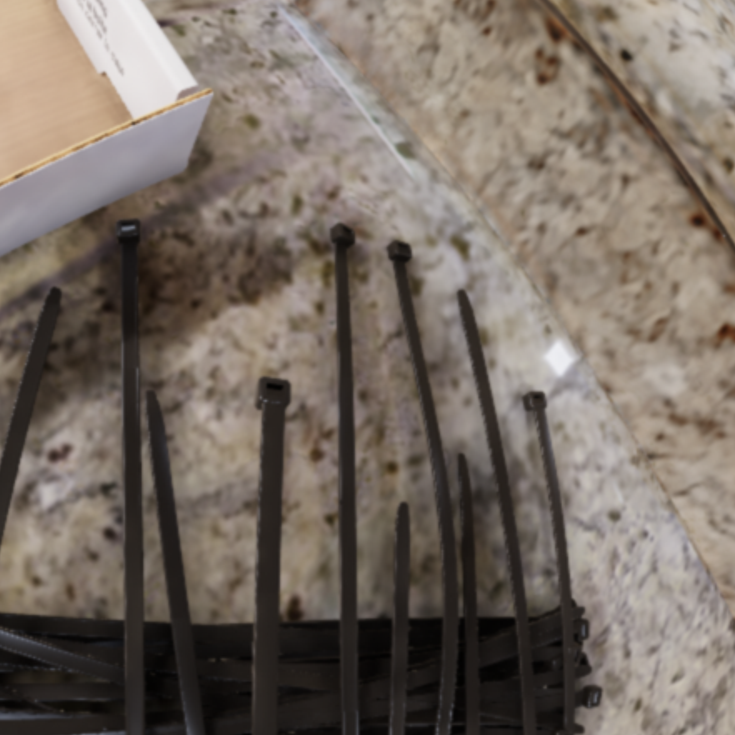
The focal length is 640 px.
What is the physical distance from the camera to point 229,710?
0.140 meters

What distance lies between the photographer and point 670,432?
0.738 ft

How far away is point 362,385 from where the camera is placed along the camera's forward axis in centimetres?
19.3

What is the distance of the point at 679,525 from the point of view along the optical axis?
24.1 centimetres

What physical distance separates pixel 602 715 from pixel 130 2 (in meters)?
0.280

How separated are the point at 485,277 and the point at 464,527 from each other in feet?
0.301

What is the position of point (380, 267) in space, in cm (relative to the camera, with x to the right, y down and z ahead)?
(0.5, -3.3, 20.8)

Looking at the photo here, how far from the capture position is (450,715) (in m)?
0.160

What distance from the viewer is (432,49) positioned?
0.665 ft

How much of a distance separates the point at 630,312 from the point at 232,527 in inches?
5.90

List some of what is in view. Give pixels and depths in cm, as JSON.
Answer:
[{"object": "zip tie", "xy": [265, 560], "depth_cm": 11.6}]

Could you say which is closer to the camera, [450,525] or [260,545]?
[260,545]

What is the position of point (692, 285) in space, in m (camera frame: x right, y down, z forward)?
(0.105, -0.027, 0.187)

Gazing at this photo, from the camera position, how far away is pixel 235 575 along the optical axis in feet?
0.528

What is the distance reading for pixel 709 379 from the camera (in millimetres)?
200

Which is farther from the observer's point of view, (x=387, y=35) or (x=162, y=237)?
(x=387, y=35)

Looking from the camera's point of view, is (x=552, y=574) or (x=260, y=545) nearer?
(x=260, y=545)

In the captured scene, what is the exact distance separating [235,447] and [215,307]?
41 mm
